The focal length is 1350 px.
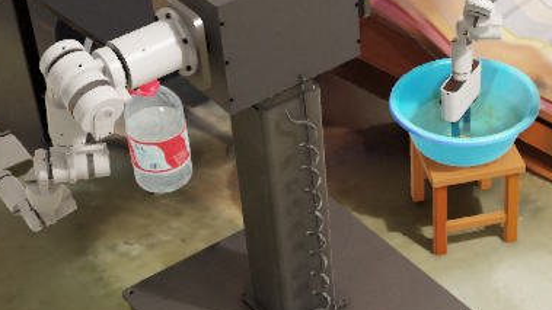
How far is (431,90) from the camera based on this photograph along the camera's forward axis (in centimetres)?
353.6

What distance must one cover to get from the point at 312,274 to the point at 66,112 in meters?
0.66

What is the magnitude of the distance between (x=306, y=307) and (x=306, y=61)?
2.070ft

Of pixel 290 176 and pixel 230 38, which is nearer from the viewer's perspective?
pixel 230 38

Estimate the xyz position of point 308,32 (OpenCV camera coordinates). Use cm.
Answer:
(5.9, -22.7, 251.6)

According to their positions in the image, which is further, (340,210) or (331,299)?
(340,210)

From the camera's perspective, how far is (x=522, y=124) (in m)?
3.28

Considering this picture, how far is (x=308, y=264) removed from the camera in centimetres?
285.9

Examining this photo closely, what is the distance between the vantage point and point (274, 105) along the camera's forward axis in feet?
8.51

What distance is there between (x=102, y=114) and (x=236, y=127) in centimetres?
42.2

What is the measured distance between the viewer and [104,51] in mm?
2375

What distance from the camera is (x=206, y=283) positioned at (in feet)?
10.10

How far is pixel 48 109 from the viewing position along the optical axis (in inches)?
97.94

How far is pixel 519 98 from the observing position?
344.9 cm

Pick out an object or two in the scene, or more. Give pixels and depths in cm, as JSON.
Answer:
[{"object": "low wooden stool", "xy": [446, 176], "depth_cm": 335.9}, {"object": "clear plastic water bottle", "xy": [166, 128], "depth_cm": 368.9}]

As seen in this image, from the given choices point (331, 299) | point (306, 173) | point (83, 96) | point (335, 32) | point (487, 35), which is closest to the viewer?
point (83, 96)

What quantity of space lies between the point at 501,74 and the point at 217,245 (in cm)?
89.0

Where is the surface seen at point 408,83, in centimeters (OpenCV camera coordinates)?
(34.1, -18.4, 348.5)
